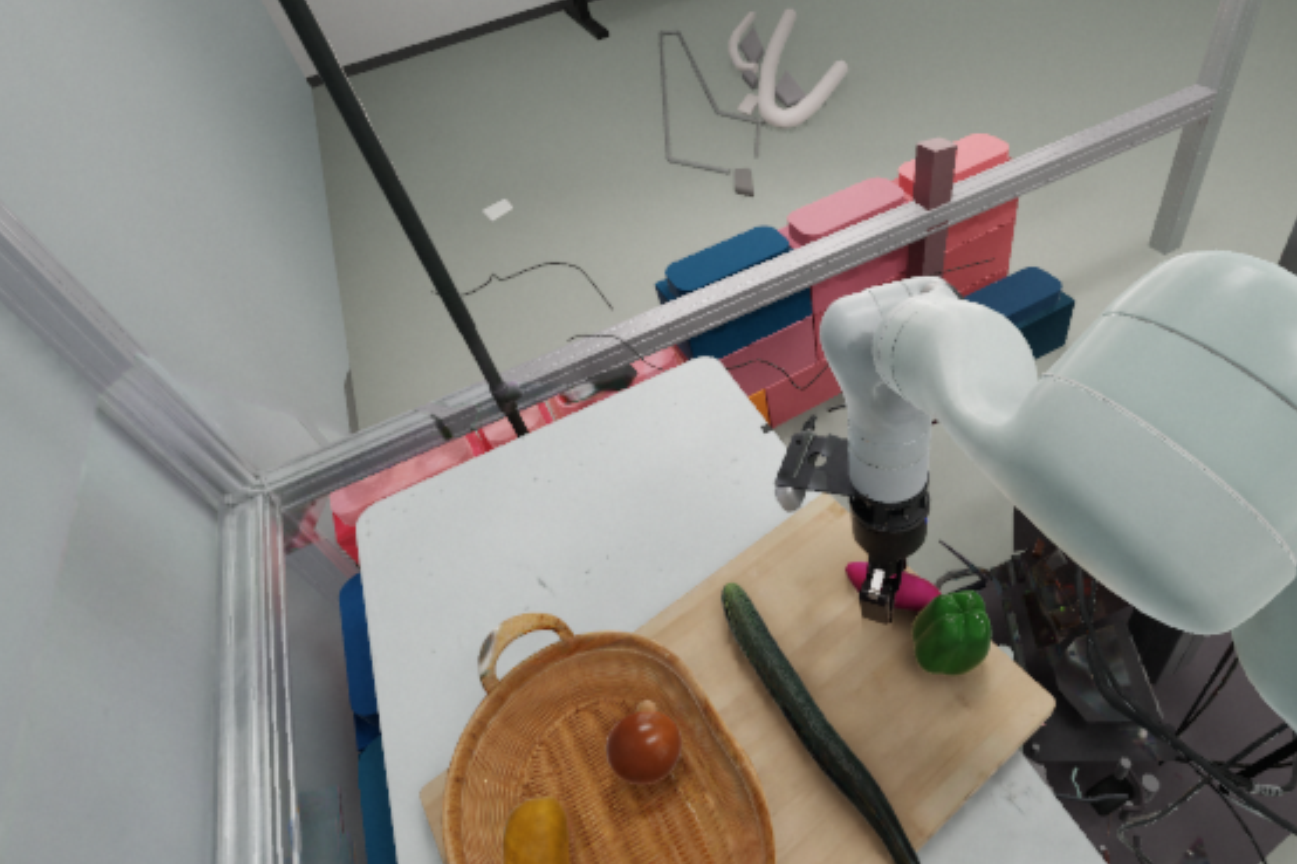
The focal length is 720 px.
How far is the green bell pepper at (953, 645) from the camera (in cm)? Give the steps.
Actual size ≈ 8.4 cm
Edges: (944, 594), (958, 674)
Size in the image = √((958 − 944)² + (674 − 594)²) = 81 px
Depth = focal length × actual size ÷ size in the image = 720 × 8.4 ÷ 81 = 74.7 cm
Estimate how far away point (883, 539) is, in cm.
67.7
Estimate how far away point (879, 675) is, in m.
0.769
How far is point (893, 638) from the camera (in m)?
0.796
